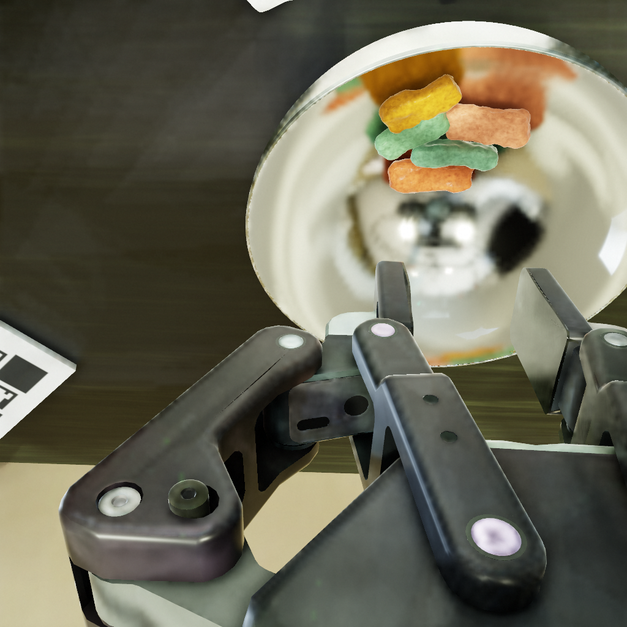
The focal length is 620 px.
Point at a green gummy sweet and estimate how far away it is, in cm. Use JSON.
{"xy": [427, 134], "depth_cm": 21.7}
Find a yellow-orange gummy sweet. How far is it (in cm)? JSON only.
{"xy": [435, 93], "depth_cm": 20.2}
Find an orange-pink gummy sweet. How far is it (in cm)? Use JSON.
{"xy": [485, 118], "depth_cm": 20.9}
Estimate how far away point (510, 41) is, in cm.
14.3
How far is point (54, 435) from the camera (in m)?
0.404
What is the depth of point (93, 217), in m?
0.265
